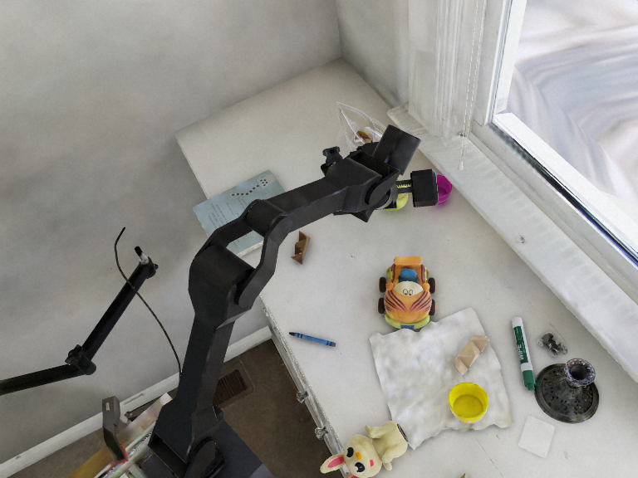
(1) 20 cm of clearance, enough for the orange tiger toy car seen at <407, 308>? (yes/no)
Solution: yes
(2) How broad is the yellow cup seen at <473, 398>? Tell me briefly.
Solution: Best guess: 5.8 cm.
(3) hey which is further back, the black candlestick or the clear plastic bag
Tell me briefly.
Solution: The clear plastic bag is the farther one.
